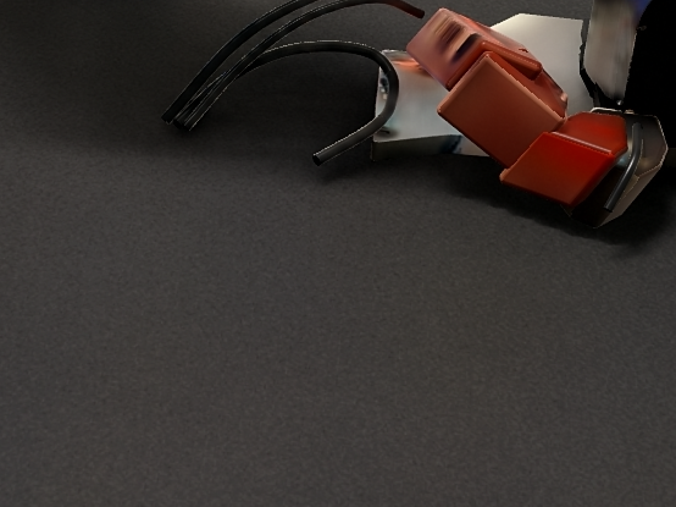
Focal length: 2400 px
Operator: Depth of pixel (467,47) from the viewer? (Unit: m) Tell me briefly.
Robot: Its depth is about 0.936 m.
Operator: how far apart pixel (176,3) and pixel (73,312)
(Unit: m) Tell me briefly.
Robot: About 0.220 m, straight-line.
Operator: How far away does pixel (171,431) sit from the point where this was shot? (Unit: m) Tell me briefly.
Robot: 0.830 m, roughly.
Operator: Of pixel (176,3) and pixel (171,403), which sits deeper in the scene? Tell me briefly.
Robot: Pixel (176,3) lies farther out.
